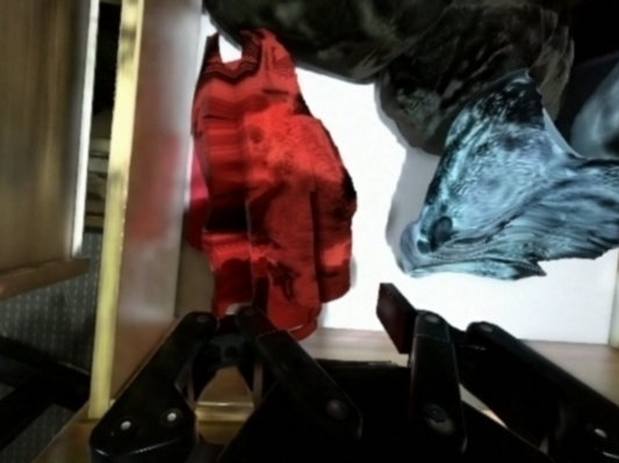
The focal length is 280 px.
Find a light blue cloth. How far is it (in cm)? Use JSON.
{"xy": [526, 197], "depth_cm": 22.4}
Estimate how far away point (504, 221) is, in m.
0.25
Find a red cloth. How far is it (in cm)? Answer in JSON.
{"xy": [292, 230], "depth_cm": 22.0}
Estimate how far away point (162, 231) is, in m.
0.24
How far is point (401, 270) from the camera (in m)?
0.34
